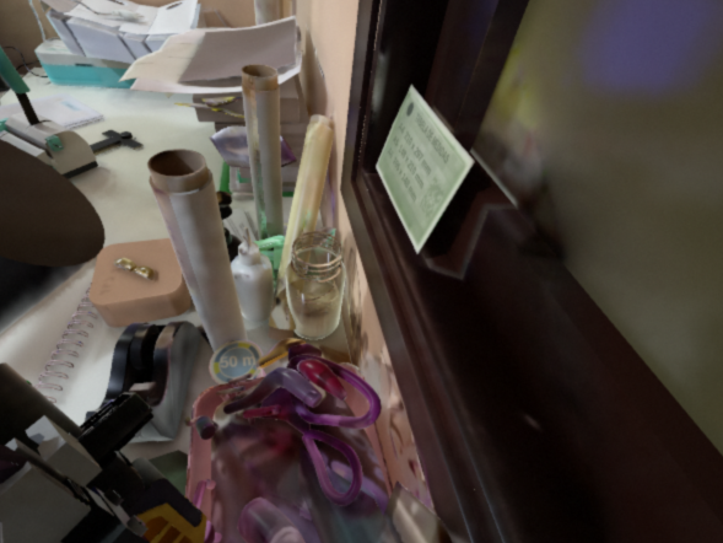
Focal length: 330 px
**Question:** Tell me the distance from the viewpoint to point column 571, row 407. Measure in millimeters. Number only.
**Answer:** 148

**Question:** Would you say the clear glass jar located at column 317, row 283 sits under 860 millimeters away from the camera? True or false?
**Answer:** true

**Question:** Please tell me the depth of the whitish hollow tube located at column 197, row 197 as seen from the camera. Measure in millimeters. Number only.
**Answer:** 219

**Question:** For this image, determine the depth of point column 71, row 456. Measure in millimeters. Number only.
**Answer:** 86

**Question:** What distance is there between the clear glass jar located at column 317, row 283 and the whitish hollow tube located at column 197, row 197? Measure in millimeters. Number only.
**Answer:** 157

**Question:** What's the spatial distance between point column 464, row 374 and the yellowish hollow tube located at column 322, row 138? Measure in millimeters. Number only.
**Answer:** 327

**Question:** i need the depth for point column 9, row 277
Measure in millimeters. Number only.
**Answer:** 101

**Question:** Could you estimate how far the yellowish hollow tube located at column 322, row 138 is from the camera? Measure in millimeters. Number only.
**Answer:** 402

